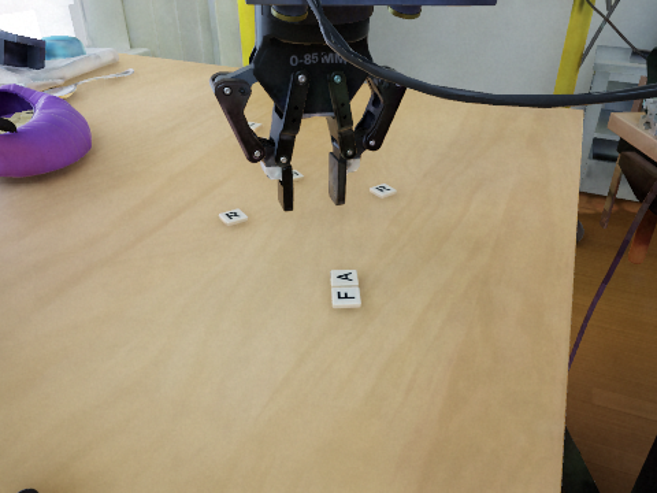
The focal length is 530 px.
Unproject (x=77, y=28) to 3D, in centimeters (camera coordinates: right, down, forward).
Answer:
(-48.9, -42.7, 107.6)

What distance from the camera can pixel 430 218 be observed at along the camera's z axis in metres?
0.451

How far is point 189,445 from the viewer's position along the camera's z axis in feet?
0.850

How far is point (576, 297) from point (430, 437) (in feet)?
4.874

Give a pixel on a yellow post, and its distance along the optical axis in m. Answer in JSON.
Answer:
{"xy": [578, 32], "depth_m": 1.563}

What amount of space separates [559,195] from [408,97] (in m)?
0.331

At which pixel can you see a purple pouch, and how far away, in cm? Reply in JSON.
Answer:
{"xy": [49, 123], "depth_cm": 52.2}

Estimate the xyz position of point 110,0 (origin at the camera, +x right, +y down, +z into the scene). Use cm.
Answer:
(-44.1, -49.9, 111.3)

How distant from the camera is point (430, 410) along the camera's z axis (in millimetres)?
274

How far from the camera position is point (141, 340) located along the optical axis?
0.324m

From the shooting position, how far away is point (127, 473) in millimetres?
247

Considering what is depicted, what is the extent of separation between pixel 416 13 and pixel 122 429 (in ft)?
0.858

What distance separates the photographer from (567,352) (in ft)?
1.011

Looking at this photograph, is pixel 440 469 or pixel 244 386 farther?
pixel 244 386

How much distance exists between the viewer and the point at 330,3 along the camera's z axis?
0.256 meters

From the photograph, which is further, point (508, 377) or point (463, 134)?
point (463, 134)

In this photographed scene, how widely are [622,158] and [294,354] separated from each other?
59.1cm

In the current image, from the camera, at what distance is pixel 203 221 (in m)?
0.448
